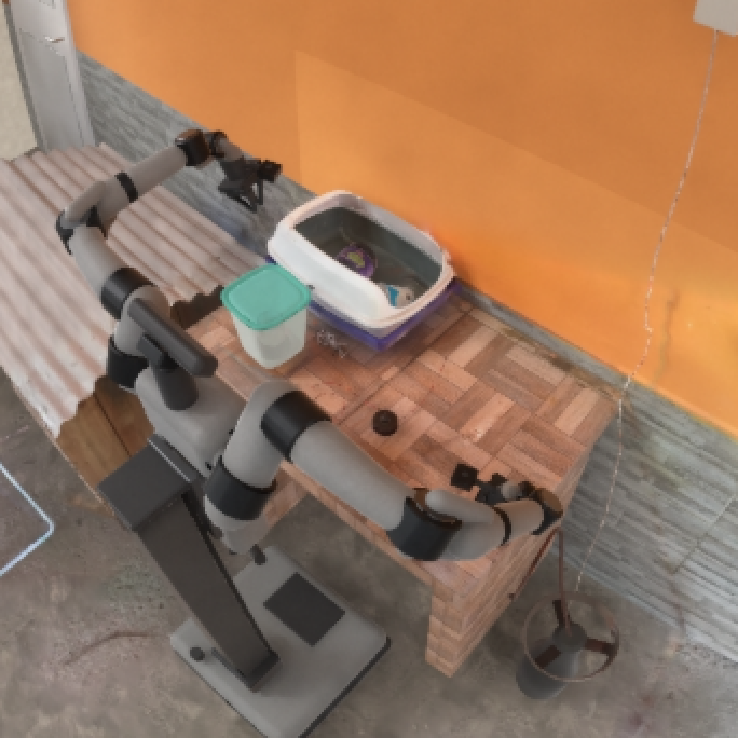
Looking at the green container lid at <253, 290> and point <42, 689>, the one further back is point <42, 689>.
Between point <469, 583> and point <301, 3>, the lens is nearest to point <469, 583>.
The depth of point <201, 555> is 125 cm.
